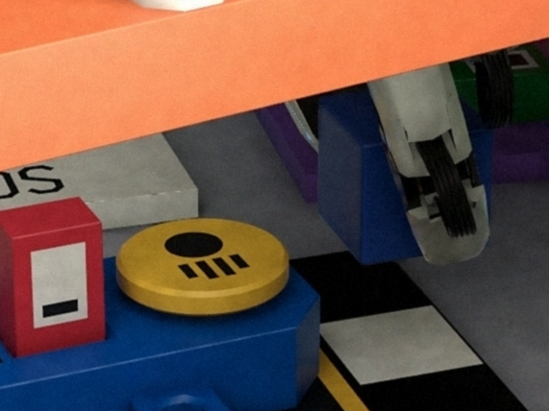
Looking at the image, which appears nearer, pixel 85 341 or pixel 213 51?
pixel 213 51

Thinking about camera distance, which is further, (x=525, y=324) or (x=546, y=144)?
(x=546, y=144)

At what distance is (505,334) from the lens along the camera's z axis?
65.6 centimetres

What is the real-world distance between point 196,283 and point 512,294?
0.103 m

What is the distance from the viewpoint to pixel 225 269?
61.0 cm

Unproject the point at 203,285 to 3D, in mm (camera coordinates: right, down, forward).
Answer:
(-15, 17, 603)

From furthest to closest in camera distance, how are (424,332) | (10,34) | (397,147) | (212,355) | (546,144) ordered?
(546,144) > (424,332) > (212,355) > (397,147) > (10,34)

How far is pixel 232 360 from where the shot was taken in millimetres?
601

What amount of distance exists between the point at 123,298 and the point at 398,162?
0.276 ft

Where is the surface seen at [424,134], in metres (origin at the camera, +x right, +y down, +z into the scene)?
(0.030, -0.014, 0.555)

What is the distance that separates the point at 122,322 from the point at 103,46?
0.188 m

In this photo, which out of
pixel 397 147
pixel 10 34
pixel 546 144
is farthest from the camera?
pixel 546 144

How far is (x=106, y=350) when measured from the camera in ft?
1.952

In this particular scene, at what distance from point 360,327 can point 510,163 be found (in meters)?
0.099

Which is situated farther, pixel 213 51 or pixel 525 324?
pixel 525 324

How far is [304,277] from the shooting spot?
26.39 inches

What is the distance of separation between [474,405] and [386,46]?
0.176 metres

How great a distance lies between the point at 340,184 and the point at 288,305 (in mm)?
29

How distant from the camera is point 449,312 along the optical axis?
666 mm

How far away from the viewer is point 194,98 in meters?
0.438

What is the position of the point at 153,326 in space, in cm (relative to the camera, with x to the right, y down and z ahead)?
(-2.6, 2.6, 60.5)

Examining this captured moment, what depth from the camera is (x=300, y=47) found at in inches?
17.52

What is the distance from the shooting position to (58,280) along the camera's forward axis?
0.591m
